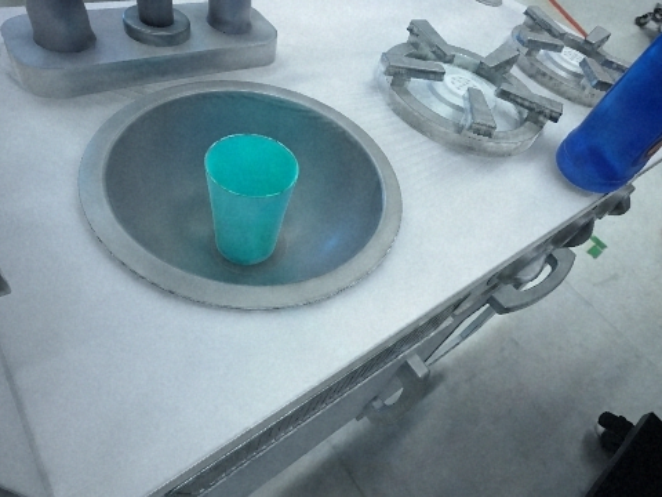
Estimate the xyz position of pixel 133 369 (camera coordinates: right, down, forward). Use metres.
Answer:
(-0.072, 0.044, 0.154)

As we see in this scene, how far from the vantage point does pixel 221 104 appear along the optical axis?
0.27 meters

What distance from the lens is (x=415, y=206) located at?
23.9 cm

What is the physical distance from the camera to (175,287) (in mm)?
174

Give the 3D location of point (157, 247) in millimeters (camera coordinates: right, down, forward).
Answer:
(-95, 0, 232)

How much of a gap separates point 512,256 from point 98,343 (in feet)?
0.67

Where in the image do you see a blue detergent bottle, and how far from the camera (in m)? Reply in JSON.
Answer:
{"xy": [655, 78], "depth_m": 0.228}

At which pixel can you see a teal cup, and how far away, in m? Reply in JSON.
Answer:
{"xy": [253, 171], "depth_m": 0.253}

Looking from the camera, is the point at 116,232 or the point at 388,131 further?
the point at 388,131

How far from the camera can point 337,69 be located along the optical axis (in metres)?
0.31

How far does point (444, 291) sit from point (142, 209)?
170 millimetres

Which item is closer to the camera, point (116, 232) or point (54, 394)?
point (54, 394)

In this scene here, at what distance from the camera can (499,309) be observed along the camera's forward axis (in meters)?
0.36

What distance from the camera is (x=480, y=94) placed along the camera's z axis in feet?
0.93

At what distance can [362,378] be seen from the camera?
0.25 metres

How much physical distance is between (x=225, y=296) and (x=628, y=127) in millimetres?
249

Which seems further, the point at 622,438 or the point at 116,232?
the point at 622,438

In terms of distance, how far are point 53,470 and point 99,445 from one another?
1.3 centimetres

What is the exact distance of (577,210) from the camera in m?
0.27
